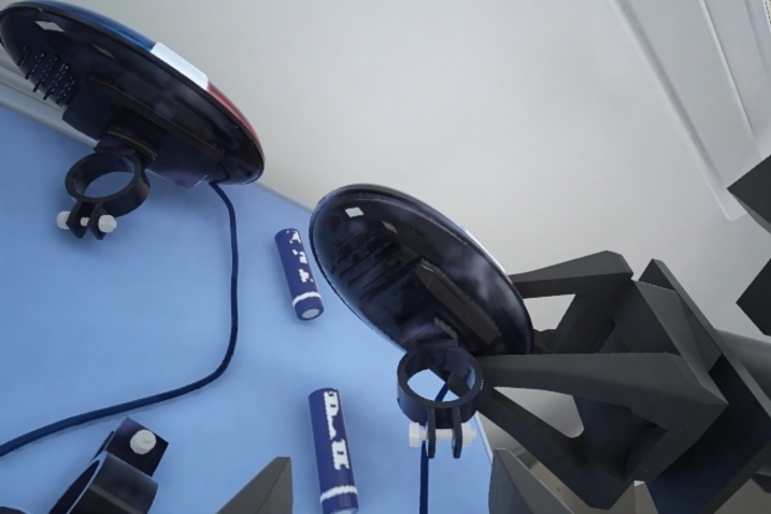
forward gripper travel left to the surface at (8, 6): 12.0 centimetres
the black siren light at (355, 248) vertical displacement from gripper boresight, wrist camera: 2.3 centimetres up
the blue battery at (329, 484) forward distance from tips along the tool axis: 6.9 centimetres
